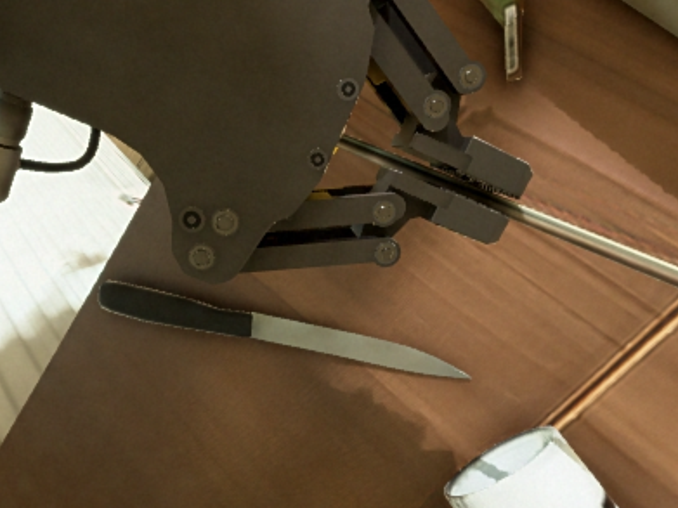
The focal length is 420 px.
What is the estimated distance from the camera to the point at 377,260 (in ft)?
0.349

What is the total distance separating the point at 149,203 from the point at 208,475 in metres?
0.180

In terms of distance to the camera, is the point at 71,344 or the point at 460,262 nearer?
the point at 460,262

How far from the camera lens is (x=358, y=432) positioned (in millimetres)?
243

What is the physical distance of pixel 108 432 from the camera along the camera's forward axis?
0.294 meters

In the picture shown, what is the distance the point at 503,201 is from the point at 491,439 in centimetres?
14.9

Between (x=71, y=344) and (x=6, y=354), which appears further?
(x=6, y=354)

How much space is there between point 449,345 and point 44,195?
1084 millimetres

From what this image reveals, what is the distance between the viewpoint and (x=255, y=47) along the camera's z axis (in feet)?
0.276

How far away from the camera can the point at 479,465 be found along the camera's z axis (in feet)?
0.689

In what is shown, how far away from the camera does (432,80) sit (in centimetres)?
10.0

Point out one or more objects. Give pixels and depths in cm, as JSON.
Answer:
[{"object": "black handled knife", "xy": [149, 307], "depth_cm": 25.5}, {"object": "green tag", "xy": [507, 0], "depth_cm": 17.8}]

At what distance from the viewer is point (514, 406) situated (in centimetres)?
22.1

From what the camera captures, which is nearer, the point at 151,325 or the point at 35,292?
the point at 151,325

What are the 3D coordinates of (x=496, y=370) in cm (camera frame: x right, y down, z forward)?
(7.0, 5.3, 22.1)

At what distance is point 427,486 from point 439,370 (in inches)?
2.44

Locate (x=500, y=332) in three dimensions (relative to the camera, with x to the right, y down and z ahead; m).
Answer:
(0.072, 0.035, 0.218)

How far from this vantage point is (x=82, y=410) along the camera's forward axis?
0.299 metres
